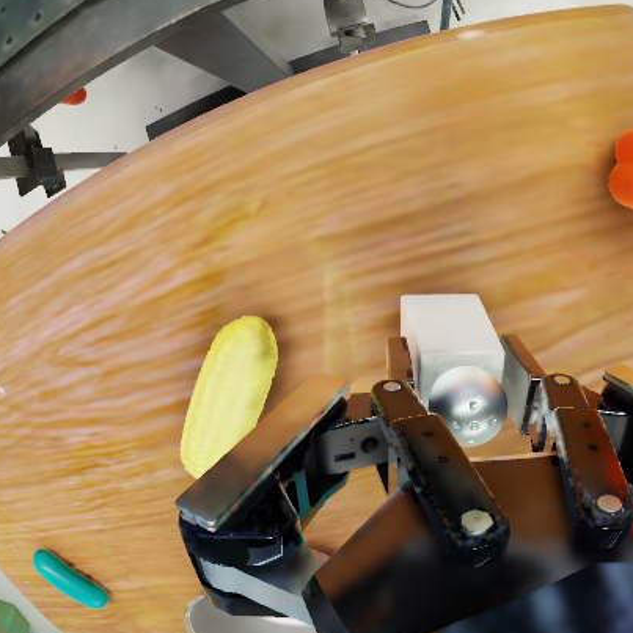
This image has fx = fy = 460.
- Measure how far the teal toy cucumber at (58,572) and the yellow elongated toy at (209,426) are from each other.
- ~9.3 inches
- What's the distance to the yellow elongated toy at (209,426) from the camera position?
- ~7.6 inches
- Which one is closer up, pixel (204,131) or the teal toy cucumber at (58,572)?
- pixel (204,131)
